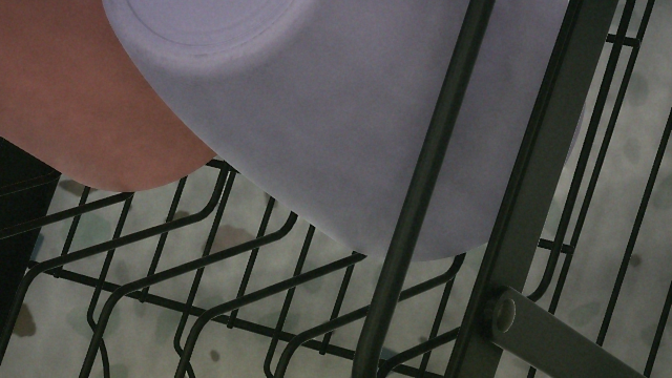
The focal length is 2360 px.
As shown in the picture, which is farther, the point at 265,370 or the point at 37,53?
the point at 265,370

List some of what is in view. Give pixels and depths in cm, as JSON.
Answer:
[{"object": "black dish rack", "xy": [578, 356], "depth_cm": 51.4}]

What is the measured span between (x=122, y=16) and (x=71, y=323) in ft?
1.222

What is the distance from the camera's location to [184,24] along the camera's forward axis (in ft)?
1.472

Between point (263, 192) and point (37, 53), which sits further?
point (263, 192)

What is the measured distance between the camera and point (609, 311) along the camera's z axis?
27.52 inches

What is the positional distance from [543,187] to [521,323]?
0.028m

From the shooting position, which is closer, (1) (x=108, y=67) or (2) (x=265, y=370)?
(1) (x=108, y=67)

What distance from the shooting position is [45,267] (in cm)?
51.2

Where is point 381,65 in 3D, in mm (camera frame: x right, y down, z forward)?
(9, -24, 456)

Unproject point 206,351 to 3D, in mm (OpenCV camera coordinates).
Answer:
(-43, 54, 788)

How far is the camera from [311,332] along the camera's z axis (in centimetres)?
48.2

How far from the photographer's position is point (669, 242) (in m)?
0.727

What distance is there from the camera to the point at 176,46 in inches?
17.62

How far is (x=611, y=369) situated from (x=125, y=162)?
0.123 meters

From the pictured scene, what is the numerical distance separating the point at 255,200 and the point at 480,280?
0.330 metres

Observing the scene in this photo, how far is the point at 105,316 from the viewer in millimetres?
497

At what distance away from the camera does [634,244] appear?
703mm
